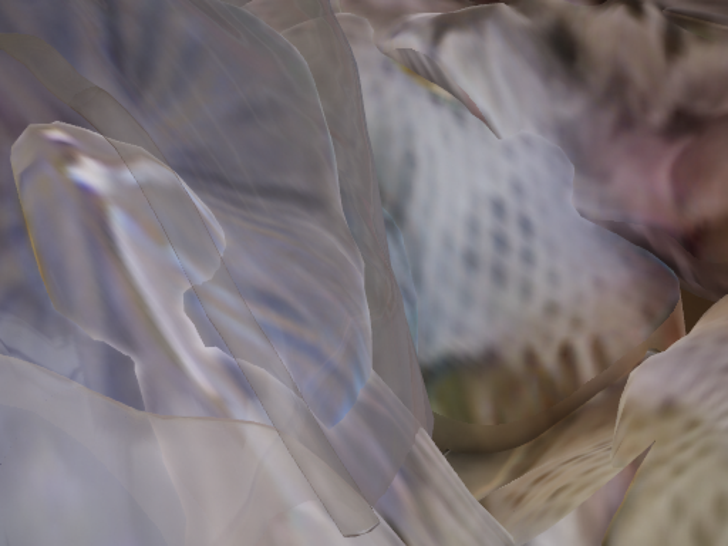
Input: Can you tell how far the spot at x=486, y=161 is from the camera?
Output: 0.966 m, roughly.
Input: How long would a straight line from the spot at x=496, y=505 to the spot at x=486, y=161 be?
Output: 0.149 m
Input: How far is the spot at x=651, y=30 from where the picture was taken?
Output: Its depth is about 0.953 m.
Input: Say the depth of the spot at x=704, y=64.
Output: I'd estimate 0.952 m.
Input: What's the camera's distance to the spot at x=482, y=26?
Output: It's roughly 0.955 m from the lens.
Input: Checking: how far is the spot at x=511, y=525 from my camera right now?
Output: Around 0.871 m.
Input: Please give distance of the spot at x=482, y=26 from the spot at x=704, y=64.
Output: Roughly 0.091 m.
